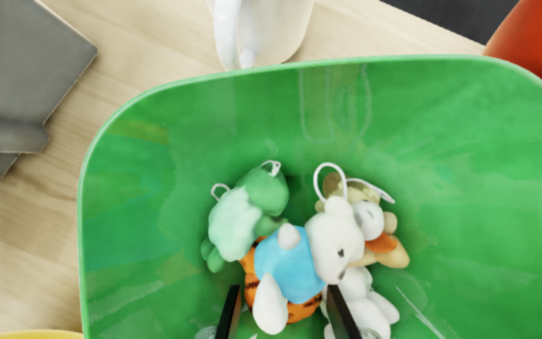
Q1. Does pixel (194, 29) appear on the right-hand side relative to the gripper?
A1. no

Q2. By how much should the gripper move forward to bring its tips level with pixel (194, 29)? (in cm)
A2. 5

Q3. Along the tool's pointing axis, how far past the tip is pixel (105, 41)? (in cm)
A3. 5

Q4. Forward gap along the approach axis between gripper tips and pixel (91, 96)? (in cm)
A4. 4

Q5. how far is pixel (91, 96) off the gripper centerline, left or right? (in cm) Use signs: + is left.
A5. 17

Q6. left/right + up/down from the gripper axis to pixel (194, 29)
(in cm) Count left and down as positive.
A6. [8, -21]

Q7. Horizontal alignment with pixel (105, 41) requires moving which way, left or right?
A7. left

